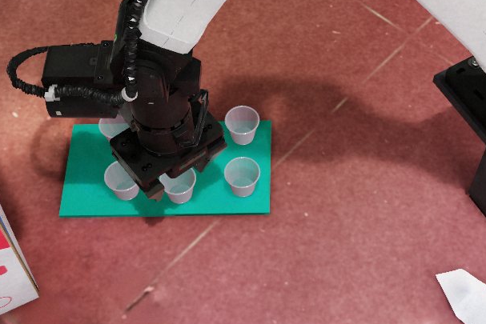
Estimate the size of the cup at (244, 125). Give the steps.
Physical span ≈ 4.5 cm
Opposite edges: (235, 106), (252, 140)
Span in the image = √((252 - 235)² + (140 - 106)²) = 38 px
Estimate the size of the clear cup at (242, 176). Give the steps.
Physical span ≈ 4.6 cm
Opposite edges: (242, 157), (242, 196)
Span in the image = 196 - 157 = 39 px
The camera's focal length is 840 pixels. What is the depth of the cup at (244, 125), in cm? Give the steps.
Depth = focal length × physical span / span in the image = 840 × 4.5 / 38 = 99.5 cm
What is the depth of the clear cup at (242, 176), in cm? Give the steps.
Depth = focal length × physical span / span in the image = 840 × 4.6 / 39 = 99.1 cm
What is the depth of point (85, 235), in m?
0.948
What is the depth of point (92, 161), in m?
0.995
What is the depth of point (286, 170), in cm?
101.4
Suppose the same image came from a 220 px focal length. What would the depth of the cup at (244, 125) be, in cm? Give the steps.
Depth = focal length × physical span / span in the image = 220 × 4.5 / 38 = 26.1 cm
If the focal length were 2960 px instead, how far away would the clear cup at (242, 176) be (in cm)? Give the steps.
Depth = focal length × physical span / span in the image = 2960 × 4.6 / 39 = 349.1 cm
